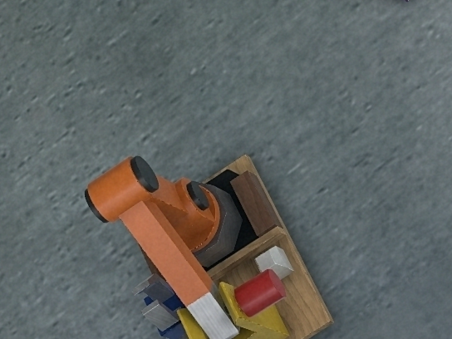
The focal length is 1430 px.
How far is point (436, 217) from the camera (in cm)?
72.8
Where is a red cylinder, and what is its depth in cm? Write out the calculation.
Position in the image: (251, 301)
Edge pixels: (239, 305), (280, 280)
Apparent size = sqrt((280 - 239)**2 + (305 - 280)**2) = 48 px
True size ~ 2.4 cm
Depth = focal length * true size / apparent size = 1430 * 2.4 / 48 = 71.5 cm
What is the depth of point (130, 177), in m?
0.667
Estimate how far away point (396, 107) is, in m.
0.756
